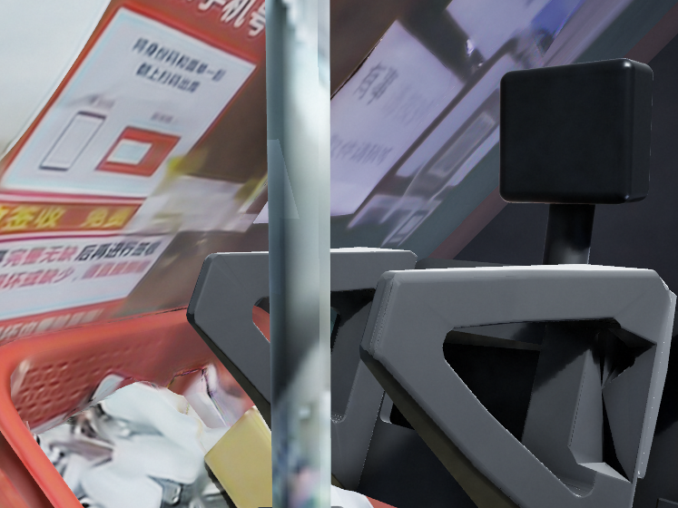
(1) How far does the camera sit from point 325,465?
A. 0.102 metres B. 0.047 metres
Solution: A
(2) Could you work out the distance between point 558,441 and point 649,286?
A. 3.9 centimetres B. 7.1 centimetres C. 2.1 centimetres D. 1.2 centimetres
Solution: A
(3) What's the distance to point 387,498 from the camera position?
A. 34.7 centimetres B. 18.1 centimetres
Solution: B
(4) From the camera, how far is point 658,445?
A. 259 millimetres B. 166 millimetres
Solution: B
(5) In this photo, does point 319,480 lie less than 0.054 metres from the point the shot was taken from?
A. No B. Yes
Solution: A
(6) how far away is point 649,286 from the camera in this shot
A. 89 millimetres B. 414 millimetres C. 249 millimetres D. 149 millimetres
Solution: D
